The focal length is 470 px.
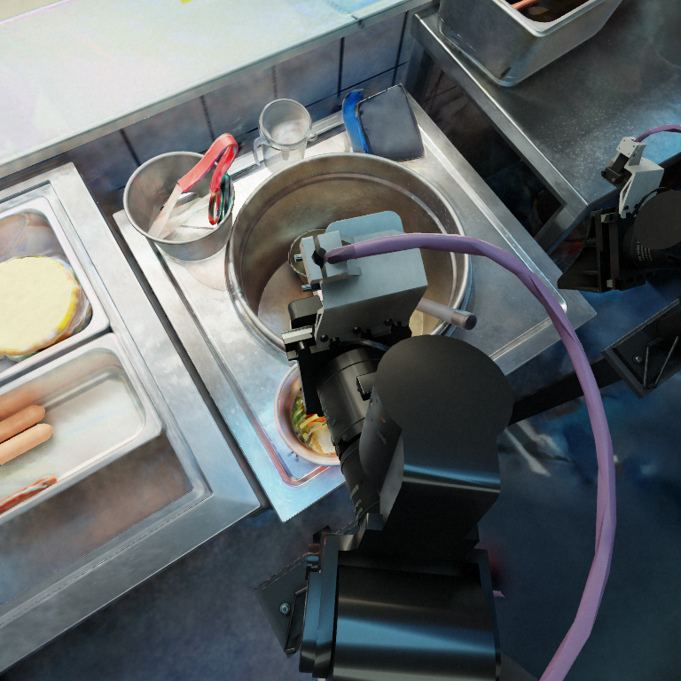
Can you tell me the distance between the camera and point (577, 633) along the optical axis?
17.9cm

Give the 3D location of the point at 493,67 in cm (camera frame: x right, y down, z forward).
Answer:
(27.3, -48.6, 83.5)

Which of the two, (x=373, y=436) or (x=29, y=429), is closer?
(x=373, y=436)

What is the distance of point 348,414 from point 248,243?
68.1 centimetres

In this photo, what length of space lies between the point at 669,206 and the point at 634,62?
2.155ft

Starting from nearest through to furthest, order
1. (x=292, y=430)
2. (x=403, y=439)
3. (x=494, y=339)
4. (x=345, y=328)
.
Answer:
(x=403, y=439) < (x=345, y=328) < (x=292, y=430) < (x=494, y=339)

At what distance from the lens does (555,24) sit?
2.352ft

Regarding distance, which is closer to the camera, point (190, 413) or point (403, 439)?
point (403, 439)

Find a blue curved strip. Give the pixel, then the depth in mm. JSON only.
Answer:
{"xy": [349, 122], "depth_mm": 915}

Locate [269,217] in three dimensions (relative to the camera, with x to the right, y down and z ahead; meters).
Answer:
(-0.141, -0.243, 0.926)

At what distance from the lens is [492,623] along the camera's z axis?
20.8 centimetres

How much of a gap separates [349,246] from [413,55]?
967 millimetres

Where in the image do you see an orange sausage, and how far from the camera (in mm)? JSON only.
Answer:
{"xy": [39, 434], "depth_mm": 666}

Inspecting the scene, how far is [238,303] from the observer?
31.57 inches

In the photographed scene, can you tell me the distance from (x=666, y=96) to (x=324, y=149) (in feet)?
2.12

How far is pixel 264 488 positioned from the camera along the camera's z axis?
0.71 metres

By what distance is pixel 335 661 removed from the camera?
0.618 ft

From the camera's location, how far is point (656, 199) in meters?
0.46

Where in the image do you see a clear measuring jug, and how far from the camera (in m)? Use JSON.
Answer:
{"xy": [277, 116], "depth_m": 0.838}

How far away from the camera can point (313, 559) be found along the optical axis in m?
0.55

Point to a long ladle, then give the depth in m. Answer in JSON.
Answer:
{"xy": [450, 314], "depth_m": 0.737}
